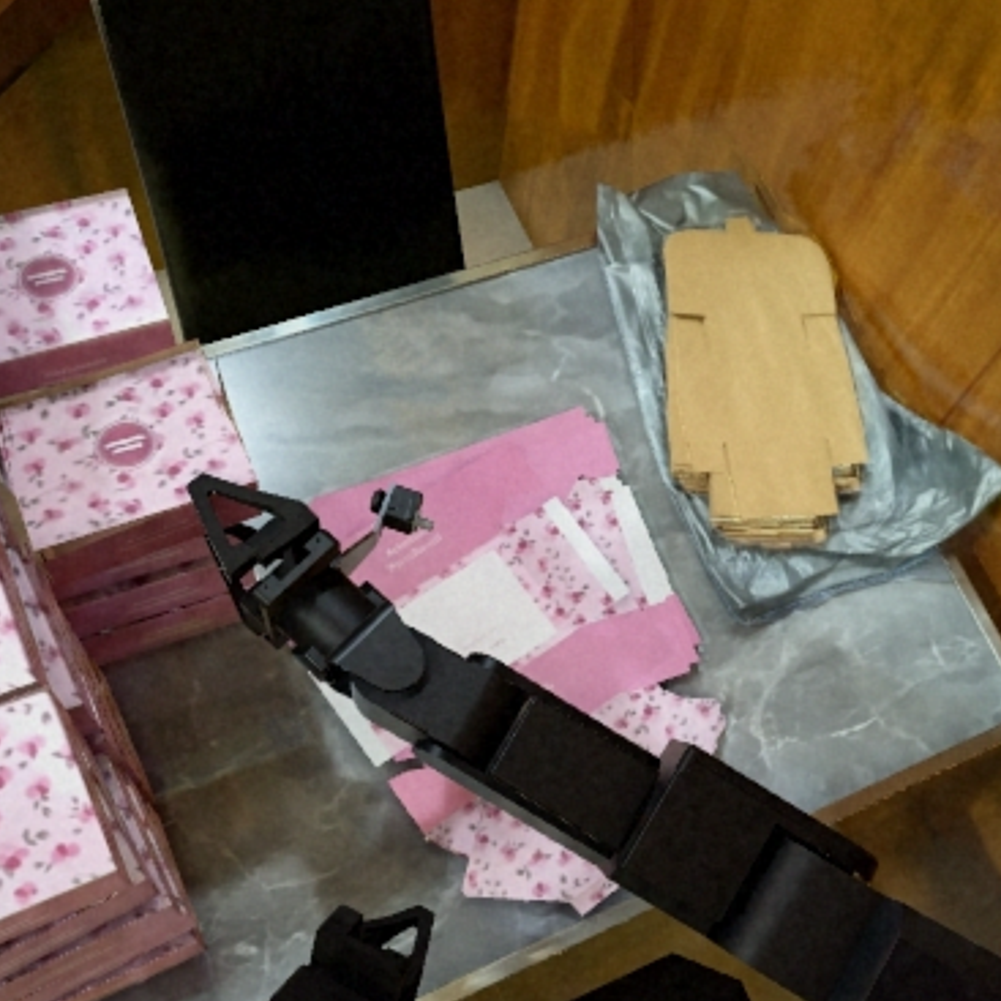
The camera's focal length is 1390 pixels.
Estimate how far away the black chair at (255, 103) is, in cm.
132.9
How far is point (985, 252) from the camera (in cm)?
119.3
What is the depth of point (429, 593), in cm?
121.7
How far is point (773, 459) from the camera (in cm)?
132.0
